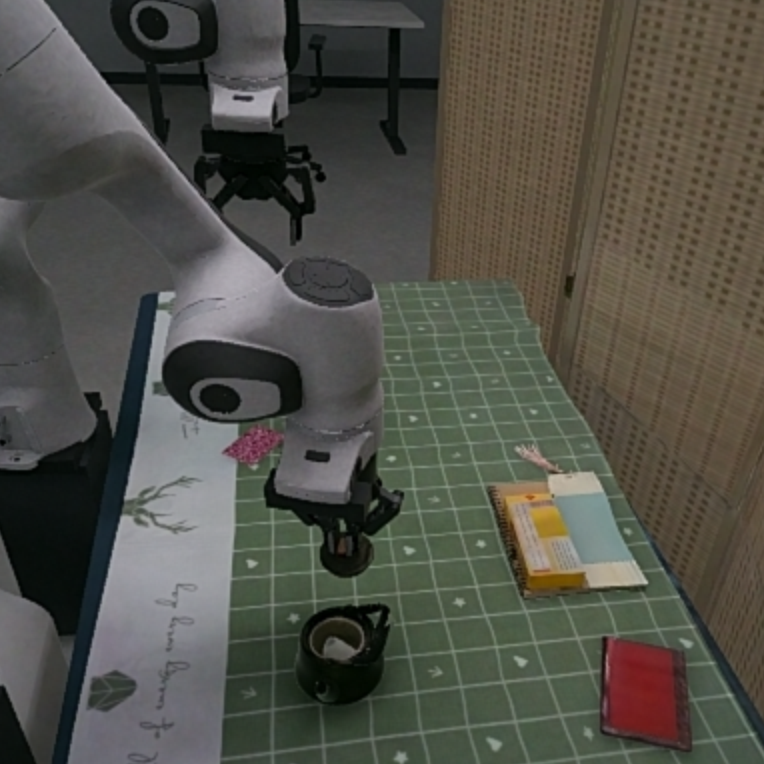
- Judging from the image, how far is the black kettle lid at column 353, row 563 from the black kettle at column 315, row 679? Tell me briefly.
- Close to 124 mm.
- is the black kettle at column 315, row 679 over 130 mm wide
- Nope
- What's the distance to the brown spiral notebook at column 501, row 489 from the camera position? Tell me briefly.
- 1102 mm from the camera.
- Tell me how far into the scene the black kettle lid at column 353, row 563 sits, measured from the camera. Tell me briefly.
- It's about 850 mm away.
